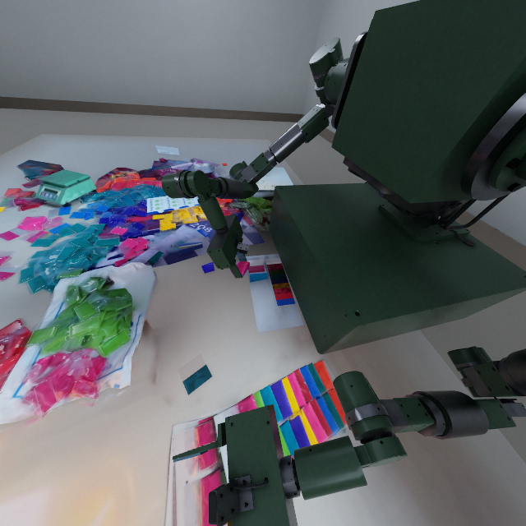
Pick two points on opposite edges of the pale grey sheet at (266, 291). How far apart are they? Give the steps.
True size ≈ 14.1 cm
Endpoints: (251, 294), (290, 288)
Size in pixels = √((290 - 251)² + (294 - 288)²) = 39 px
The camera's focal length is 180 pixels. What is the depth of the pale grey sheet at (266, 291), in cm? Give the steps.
Depth = focal length · true size / size in pixels = 180 · 14.1 / 39 = 65.1 cm
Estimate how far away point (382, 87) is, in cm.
30.2
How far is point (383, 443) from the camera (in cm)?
21.6
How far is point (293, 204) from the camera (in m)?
0.55
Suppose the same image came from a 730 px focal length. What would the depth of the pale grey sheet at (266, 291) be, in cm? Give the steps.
Depth = focal length · true size / size in pixels = 730 · 14.1 / 39 = 263.9 cm
